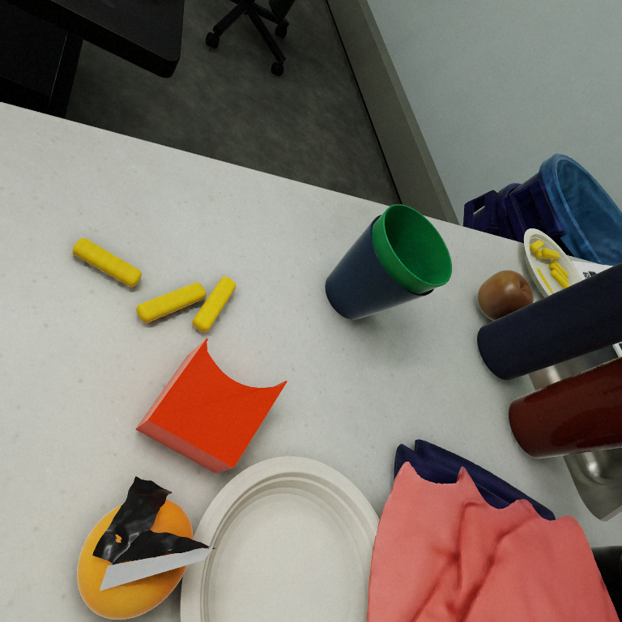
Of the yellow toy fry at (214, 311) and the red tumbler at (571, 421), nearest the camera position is the yellow toy fry.
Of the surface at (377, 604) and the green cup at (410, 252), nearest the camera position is the surface at (377, 604).
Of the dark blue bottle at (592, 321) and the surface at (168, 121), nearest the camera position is the dark blue bottle at (592, 321).
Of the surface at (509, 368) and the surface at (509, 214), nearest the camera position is the surface at (509, 368).
